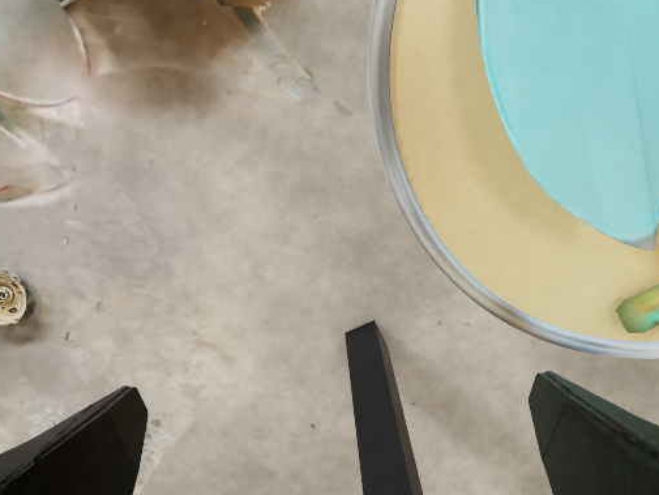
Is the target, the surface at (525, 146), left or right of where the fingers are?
Confirmed: right.
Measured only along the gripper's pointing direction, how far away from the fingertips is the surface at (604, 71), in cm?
The surface at (604, 71): 21.7 cm.
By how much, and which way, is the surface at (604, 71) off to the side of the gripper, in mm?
I'd say 139 mm to the right.
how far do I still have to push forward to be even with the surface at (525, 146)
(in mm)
Approx. 196 mm.
